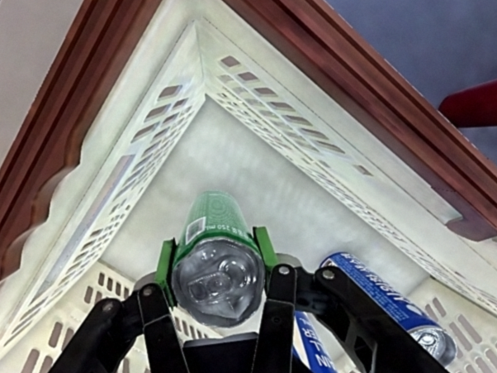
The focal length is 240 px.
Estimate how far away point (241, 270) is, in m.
0.123
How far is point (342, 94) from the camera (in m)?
0.070
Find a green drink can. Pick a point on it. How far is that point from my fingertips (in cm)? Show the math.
Where the fingertips would meet: at (215, 243), depth ≈ 16.4 cm
Green drink can: at (227, 272), depth ≈ 12.3 cm
Forward = object depth - fingertip depth = 12.3 - 16.4 = -4.1 cm
Right of the fingertips ≈ 0.6 cm
Down from the fingertips ≈ 1.0 cm
Distance = √(forward² + right² + down²) = √((-4.1)² + 0.6² + 1.0²) = 4.3 cm
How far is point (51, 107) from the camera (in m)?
0.069
